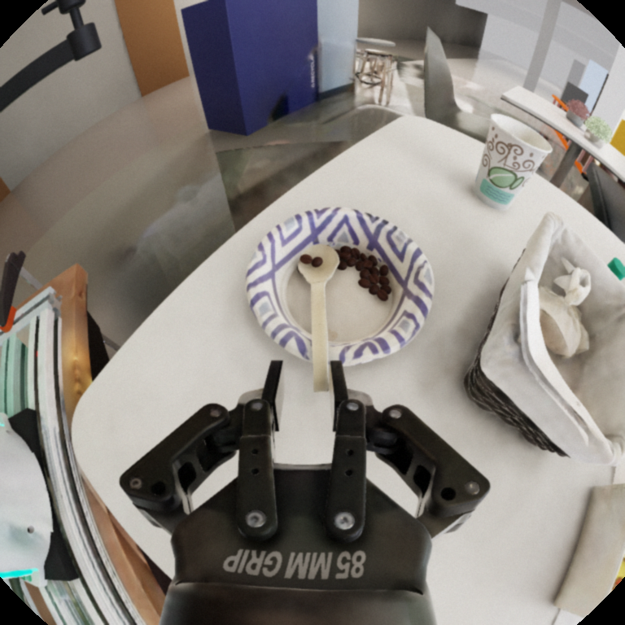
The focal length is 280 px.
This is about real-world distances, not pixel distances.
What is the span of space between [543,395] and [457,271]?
0.17 meters

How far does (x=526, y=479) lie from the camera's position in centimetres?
16.2

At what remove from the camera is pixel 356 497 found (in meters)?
0.07

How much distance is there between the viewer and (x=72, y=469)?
0.567ft

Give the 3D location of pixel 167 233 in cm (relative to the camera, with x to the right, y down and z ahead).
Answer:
(-76.6, -41.4, 131.3)

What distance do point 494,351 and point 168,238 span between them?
149.7 cm

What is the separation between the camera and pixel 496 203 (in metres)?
0.30

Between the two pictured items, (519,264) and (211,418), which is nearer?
(211,418)

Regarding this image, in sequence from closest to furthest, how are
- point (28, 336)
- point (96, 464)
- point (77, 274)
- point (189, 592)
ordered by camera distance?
point (189, 592) < point (96, 464) < point (28, 336) < point (77, 274)

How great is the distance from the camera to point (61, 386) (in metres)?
0.22

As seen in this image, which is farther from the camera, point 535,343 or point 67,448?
point 67,448

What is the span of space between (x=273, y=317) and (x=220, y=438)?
101 mm

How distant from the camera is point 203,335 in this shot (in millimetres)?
235

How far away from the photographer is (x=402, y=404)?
204 millimetres

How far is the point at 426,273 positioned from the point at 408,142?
31.1cm

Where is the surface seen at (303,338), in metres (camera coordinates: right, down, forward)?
(-0.006, 0.018, 0.194)

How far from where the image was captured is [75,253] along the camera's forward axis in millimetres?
1301
